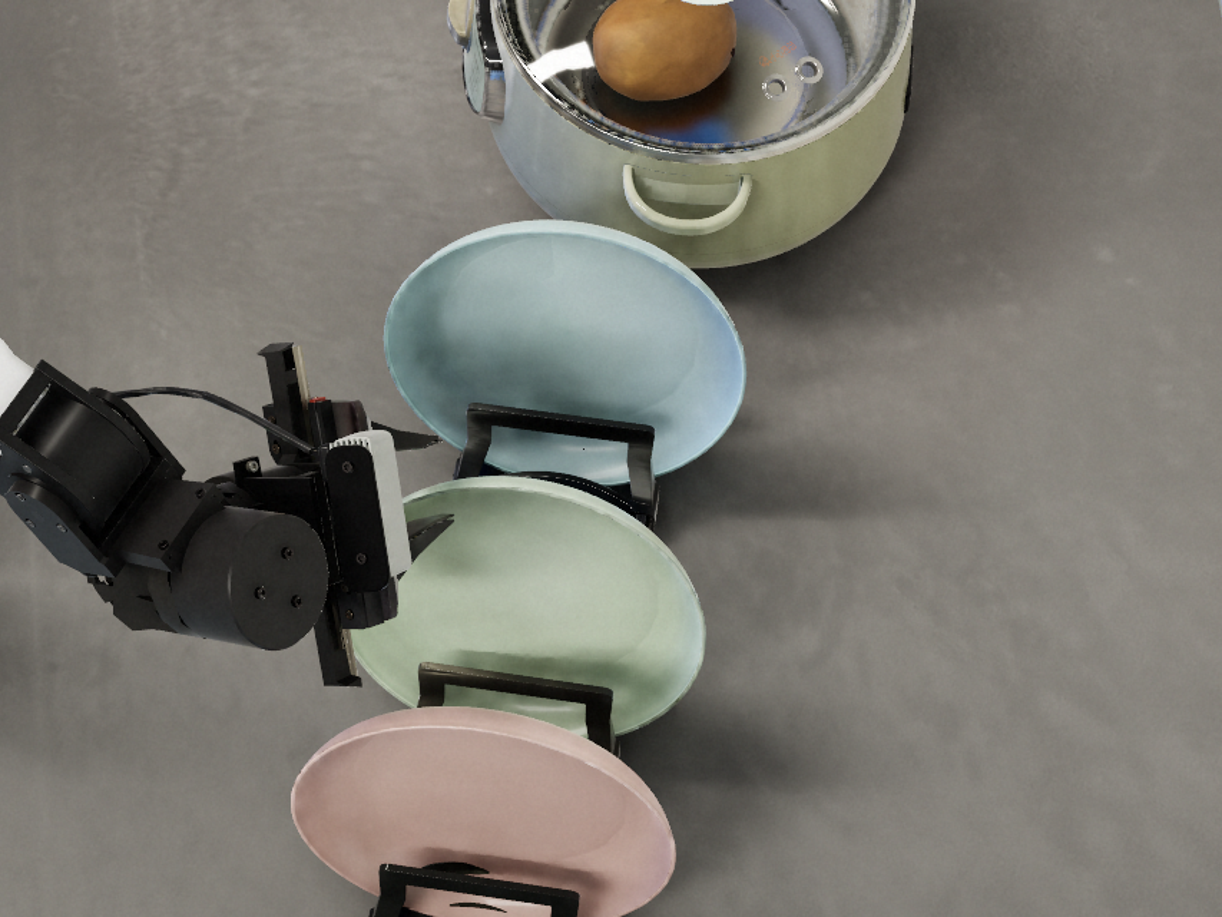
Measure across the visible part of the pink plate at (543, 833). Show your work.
Real size ~ 19.2 cm
Edges: (292, 788), (668, 826)
Size in the image = sqrt((668 - 292)**2 + (826 - 788)**2) = 378 px
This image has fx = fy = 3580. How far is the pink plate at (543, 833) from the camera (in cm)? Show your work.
Distance from the camera = focal length * real size / size in the image = 3580 * 19.2 / 378 = 181.8 cm
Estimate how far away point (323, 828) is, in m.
1.851
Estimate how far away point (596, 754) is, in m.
1.747
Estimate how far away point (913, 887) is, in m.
1.913
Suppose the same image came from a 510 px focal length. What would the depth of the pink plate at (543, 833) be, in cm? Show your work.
Distance from the camera = focal length * real size / size in the image = 510 * 19.2 / 378 = 25.9 cm
